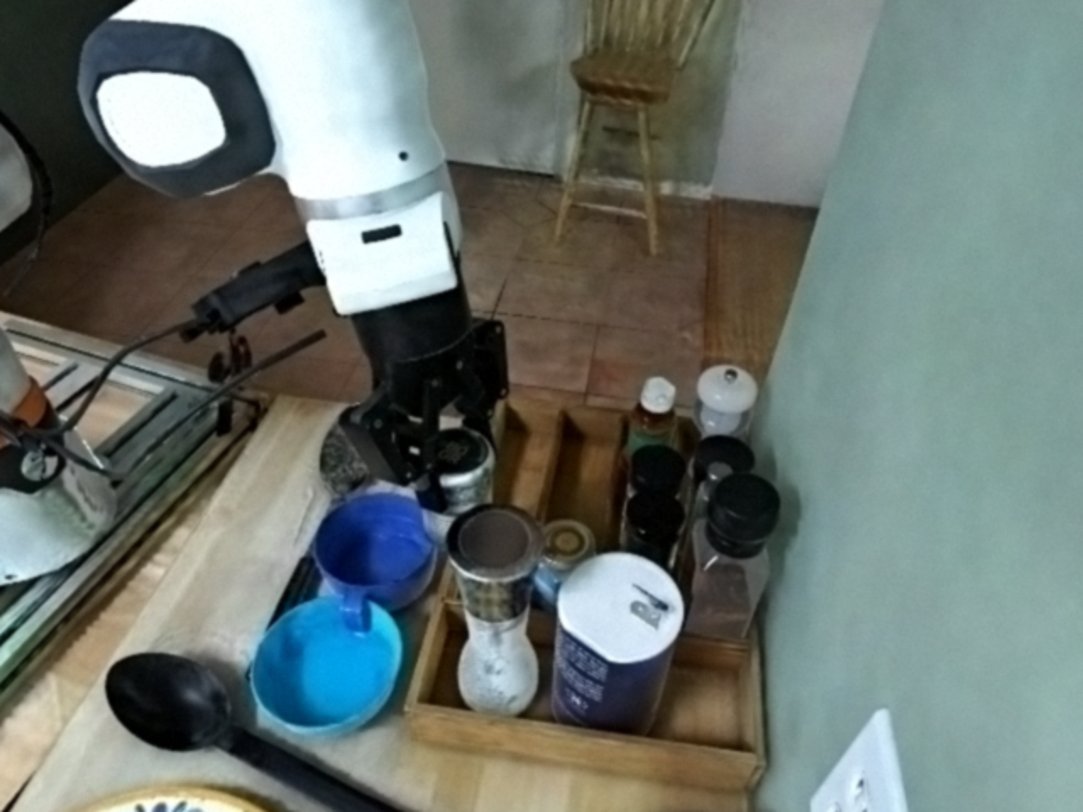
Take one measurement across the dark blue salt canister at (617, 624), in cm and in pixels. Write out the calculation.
True span ~ 13.1 cm
Opposite edges: (602, 730), (628, 553)
Span in pixels = sqrt((628 - 602)**2 + (730 - 553)**2) = 179 px
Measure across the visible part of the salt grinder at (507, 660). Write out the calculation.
True span ~ 5.8 cm
Opposite edges: (460, 660), (536, 660)
Span in pixels = 536 - 460 = 76 px
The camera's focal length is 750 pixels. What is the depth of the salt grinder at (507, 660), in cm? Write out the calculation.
Depth = focal length * true span / span in pixels = 750 * 5.8 / 76 = 57.2 cm
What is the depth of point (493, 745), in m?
0.574
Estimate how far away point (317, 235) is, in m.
0.395
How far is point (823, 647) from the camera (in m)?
0.464
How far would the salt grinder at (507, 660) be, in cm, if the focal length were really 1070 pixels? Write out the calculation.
Depth = focal length * true span / span in pixels = 1070 * 5.8 / 76 = 81.7 cm
